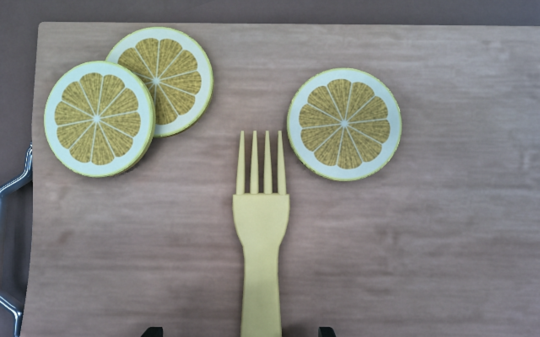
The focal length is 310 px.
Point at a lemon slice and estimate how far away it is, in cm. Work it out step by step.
Pixel: (340, 128)
Edges: (286, 124), (401, 124)
Span in pixels = 401 - 286 = 115 px
True span ≈ 5.7 cm
Depth = focal length * true span / span in pixels = 310 * 5.7 / 115 = 15.4 cm
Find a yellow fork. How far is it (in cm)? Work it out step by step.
Pixel: (260, 277)
Edges: (237, 233), (284, 233)
Span in pixels = 284 - 237 = 47 px
True span ≈ 2.3 cm
Depth = focal length * true span / span in pixels = 310 * 2.3 / 47 = 15.2 cm
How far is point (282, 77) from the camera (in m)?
0.164
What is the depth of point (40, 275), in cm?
15.7
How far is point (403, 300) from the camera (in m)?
0.155
